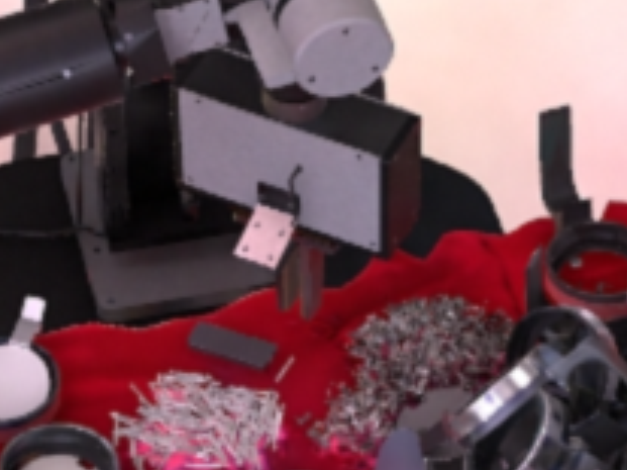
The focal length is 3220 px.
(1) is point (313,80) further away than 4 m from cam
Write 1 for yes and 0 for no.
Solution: 0
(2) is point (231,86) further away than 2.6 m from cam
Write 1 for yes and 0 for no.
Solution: 0
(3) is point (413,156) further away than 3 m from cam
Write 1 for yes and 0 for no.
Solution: 0
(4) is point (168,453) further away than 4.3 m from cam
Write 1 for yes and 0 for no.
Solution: 0
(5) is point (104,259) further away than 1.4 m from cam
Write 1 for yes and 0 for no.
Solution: 1
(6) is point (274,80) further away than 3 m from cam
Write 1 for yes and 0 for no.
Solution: 0
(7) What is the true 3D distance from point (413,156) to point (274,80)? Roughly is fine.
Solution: around 0.2 m
